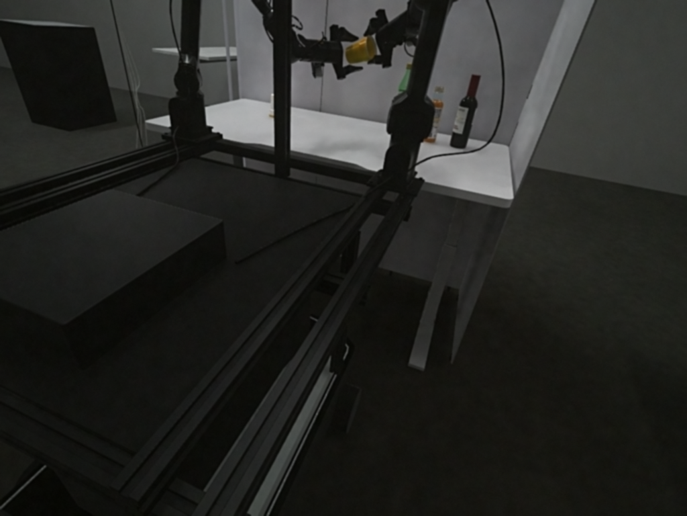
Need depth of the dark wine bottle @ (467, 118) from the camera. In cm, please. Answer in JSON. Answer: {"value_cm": 122.8}
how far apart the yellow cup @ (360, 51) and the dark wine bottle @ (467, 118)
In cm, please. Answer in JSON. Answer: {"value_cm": 43.2}
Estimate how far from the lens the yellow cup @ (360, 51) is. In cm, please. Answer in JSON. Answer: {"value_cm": 106.9}
